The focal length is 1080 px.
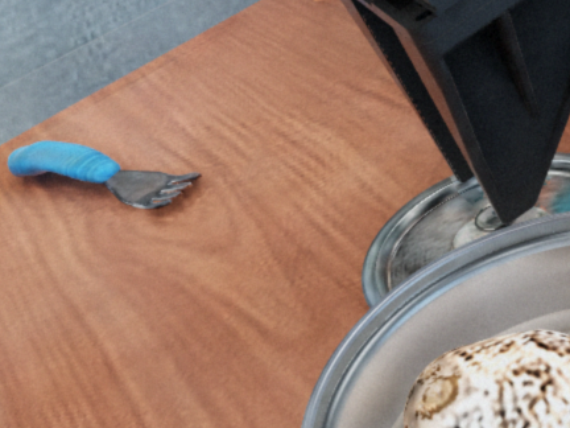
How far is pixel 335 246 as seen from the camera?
398 millimetres

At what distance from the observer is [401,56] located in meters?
0.337

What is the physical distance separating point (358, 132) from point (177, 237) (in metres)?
0.089

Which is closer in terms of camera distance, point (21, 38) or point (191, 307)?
point (191, 307)

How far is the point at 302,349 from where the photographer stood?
35.7 cm

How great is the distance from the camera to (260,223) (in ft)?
1.413

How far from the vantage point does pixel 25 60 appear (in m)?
0.680

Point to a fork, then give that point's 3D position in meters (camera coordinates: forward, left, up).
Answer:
[82, 165], at (0.504, 0.094, 0.022)

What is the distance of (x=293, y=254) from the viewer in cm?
40.4

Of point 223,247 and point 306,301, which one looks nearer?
point 306,301

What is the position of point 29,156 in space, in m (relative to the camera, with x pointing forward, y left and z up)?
(0.526, 0.123, 0.028)

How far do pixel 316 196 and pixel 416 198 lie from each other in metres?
0.052

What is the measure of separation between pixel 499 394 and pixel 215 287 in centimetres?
22.9

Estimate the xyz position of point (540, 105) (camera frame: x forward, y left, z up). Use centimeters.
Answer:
(31.4, -7.5, 3.2)

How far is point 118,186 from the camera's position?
0.492 meters

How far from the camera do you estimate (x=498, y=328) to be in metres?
0.235

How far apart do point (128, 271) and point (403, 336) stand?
232 millimetres

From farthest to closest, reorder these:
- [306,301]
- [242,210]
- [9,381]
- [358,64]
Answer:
[358,64] > [242,210] > [9,381] > [306,301]
